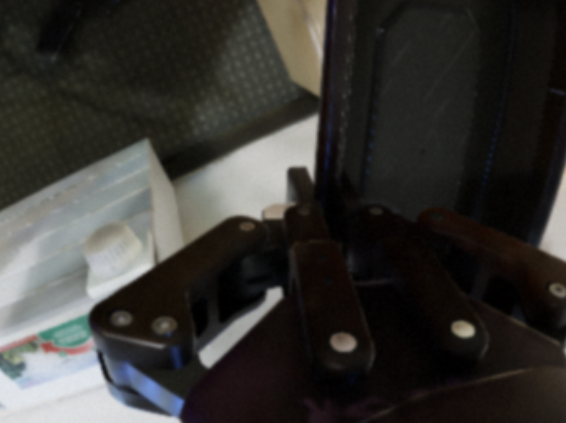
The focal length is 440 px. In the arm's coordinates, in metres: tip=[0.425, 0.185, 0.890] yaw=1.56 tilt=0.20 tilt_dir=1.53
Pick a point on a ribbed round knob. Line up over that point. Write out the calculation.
Ribbed round knob: pixel (123, 252)
Where the gripper would land: (176, 27)
Gap right in the image: about -0.105 m
Gap up in the image: about -0.175 m
Image right, in the arm's axes = (cos(yaw), sin(yaw)) = (cos(1.56), sin(1.56)) = (0.011, 1.000)
Image up, in the arm's axes = (-sin(yaw), cos(yaw)) = (-1.000, 0.011)
Move = gap right * image right + gap up * image up = -0.105 * (0.011, 1.000) + (-0.175) * (-1.000, 0.011) = (0.174, -0.107) m
Goal = tip + move = (0.425, 0.185) + (0.174, -0.107) = (0.599, 0.078) m
Length of the move = sqrt(0.174^2 + (-0.107)^2) = 0.204 m
Already lined up (within 0.02 m)? 0.204 >= 0.02, so no
